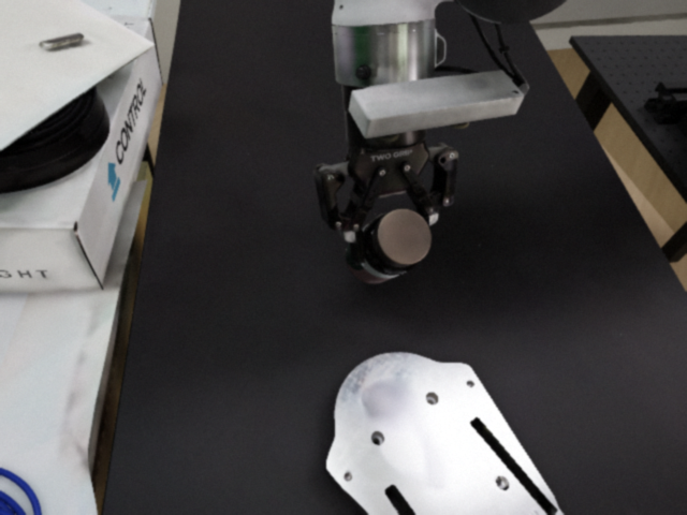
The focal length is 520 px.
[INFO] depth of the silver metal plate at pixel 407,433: 51.4cm
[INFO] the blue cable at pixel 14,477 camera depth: 49.5cm
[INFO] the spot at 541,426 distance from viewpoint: 55.6cm
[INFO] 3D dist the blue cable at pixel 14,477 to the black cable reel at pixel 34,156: 31.5cm
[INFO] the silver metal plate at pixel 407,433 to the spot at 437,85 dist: 32.7cm
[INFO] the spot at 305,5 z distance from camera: 102.1cm
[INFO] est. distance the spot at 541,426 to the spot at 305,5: 86.6cm
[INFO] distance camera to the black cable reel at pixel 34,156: 53.3cm
